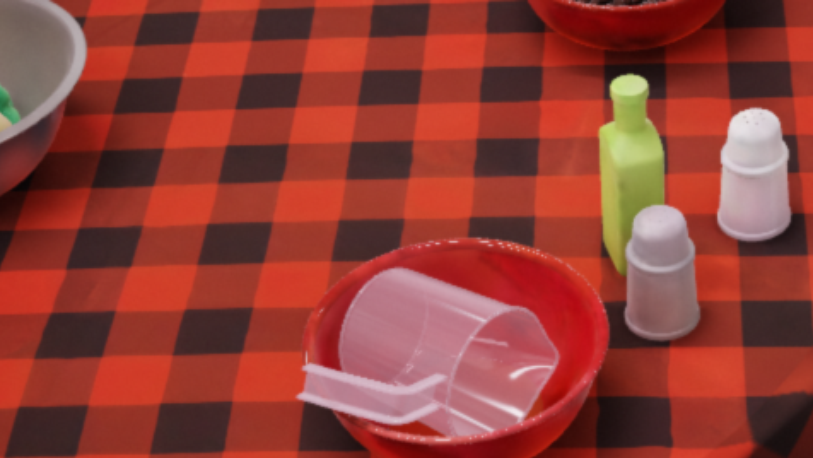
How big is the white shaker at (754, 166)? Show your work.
Physical span ≈ 7.8 cm
Edge pixels: (754, 109), (754, 240)
Span in the image = 240 − 109 = 131 px
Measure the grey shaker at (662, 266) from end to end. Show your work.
Physical span ≈ 7.8 cm
Edge pixels: (662, 205), (662, 340)
Span in the image = 340 − 205 = 135 px
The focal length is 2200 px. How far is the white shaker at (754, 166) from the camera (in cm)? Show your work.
Depth = focal length × physical span ÷ span in the image = 2200 × 7.8 ÷ 131 = 131.0 cm
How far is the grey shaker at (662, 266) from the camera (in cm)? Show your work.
Depth = focal length × physical span ÷ span in the image = 2200 × 7.8 ÷ 135 = 127.1 cm
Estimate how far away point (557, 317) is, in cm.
120.3
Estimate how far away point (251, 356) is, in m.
1.242
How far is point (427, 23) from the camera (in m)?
1.493
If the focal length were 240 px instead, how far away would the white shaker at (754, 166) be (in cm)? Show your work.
Depth = focal length × physical span ÷ span in the image = 240 × 7.8 ÷ 131 = 14.3 cm
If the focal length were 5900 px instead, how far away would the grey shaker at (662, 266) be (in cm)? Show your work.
Depth = focal length × physical span ÷ span in the image = 5900 × 7.8 ÷ 135 = 340.9 cm
